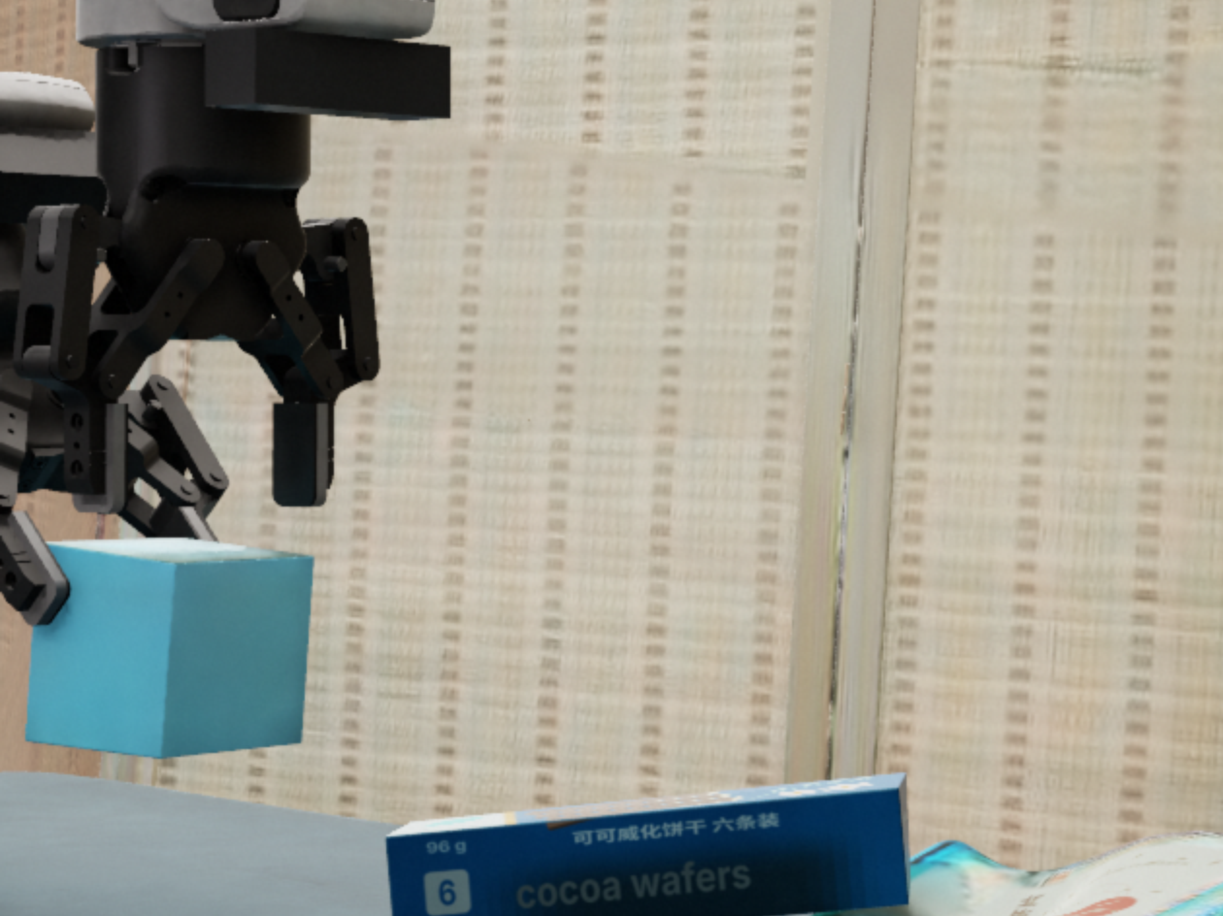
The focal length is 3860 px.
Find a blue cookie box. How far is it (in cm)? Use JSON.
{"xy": [824, 825], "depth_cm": 150.3}
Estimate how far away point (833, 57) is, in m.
1.881
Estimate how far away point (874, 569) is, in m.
1.858
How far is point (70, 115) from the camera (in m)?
1.432
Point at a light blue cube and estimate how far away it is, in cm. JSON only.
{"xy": [98, 668], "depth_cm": 134.8}
